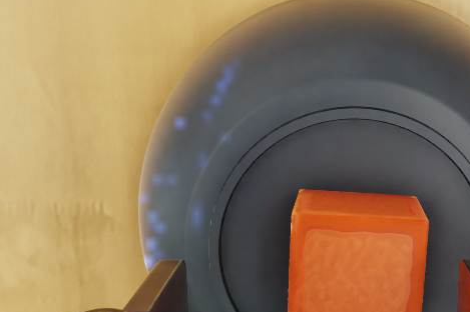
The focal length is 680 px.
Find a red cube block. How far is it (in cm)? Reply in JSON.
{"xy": [376, 278], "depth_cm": 18.7}
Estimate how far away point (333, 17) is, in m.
0.224
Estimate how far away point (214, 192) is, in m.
0.214
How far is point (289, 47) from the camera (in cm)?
21.5
